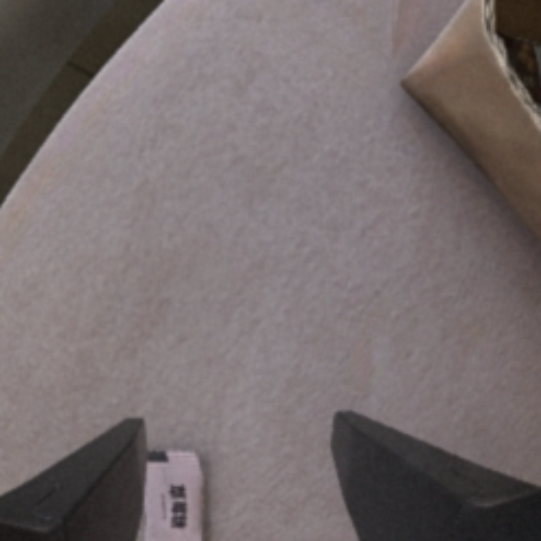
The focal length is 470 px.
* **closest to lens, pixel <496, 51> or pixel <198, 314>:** pixel <496, 51>
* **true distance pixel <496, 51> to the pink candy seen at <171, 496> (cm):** 17.0
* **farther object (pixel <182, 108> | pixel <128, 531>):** pixel <182, 108>
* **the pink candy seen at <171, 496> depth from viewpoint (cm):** 15.3
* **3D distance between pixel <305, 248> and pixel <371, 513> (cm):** 9.4
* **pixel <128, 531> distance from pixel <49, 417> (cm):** 9.2
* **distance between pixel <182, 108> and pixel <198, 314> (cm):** 6.9
